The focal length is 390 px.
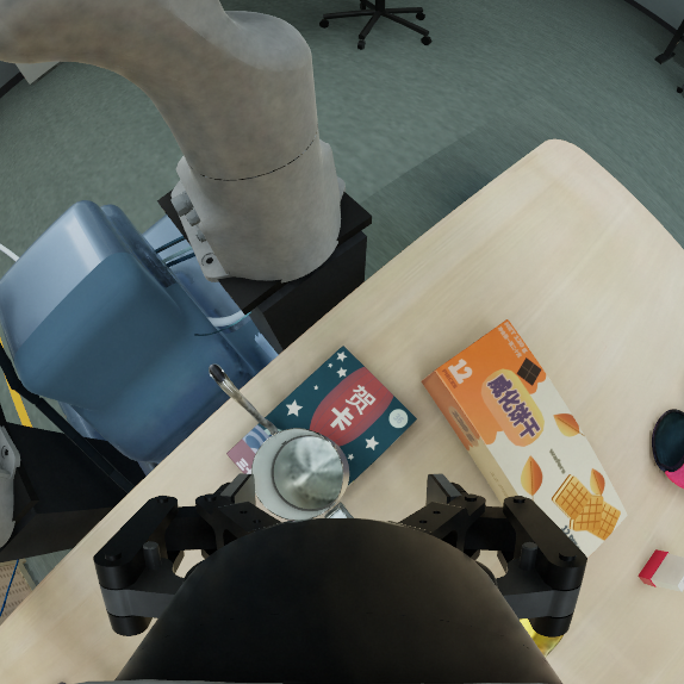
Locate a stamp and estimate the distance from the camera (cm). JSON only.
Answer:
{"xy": [676, 570], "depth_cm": 24.0}

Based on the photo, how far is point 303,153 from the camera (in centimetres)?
26.8

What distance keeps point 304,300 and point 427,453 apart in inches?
8.41

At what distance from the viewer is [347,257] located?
1.391 ft

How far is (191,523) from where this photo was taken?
126mm

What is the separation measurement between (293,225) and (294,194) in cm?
3.6

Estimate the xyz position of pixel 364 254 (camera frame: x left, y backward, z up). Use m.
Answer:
(-0.026, -0.446, 0.102)

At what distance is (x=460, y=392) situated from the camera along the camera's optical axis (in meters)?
0.30

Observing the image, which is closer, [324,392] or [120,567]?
[120,567]

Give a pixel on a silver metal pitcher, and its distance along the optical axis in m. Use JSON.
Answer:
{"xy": [316, 472], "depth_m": 0.318}

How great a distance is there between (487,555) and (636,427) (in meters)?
0.22

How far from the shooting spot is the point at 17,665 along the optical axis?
24.8 centimetres

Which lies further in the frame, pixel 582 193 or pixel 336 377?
pixel 582 193

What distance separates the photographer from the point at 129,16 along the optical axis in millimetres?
110

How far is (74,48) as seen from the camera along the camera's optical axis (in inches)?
4.45

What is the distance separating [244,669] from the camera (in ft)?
0.08

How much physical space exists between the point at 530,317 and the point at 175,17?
394mm

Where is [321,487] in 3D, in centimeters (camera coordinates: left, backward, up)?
(1.8, -31.4, -12.4)

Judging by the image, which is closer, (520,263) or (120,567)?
(120,567)
